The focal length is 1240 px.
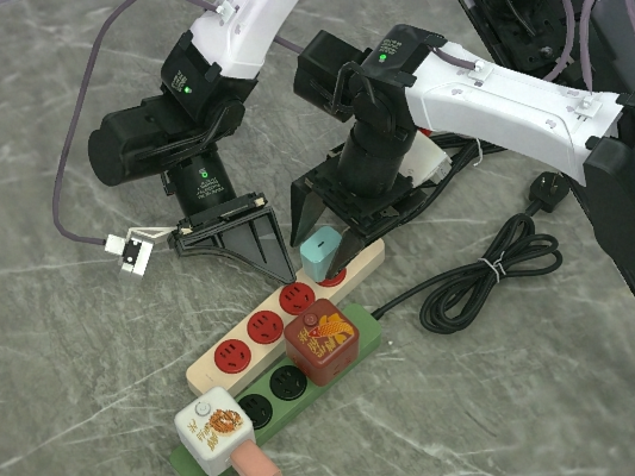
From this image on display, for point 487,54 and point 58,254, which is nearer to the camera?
point 58,254

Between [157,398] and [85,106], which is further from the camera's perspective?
[85,106]

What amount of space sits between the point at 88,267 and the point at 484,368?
1.415 ft

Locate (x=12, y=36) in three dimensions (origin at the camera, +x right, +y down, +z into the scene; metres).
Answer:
(-0.363, -0.241, 1.476)

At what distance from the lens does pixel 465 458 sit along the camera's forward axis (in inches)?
47.84

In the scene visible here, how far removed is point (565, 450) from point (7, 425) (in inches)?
21.84

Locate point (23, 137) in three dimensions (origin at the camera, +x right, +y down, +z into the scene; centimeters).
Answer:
(-33.4, -11.4, 140.8)

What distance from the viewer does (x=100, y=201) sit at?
4.478 ft

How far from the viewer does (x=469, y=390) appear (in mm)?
1248

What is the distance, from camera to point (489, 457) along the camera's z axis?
121.5cm

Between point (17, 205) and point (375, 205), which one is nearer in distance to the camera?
point (375, 205)

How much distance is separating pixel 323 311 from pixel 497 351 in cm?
19.8

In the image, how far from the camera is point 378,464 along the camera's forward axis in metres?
1.215

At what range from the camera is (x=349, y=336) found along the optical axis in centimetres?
118.2

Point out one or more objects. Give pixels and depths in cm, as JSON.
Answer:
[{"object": "red cube plug", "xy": [328, 345], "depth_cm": 117.8}, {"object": "white cube plug", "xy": [222, 426], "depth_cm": 114.3}]

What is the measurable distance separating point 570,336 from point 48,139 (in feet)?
2.024

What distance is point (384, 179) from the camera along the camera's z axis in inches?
46.27

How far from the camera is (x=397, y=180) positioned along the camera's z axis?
1.218m
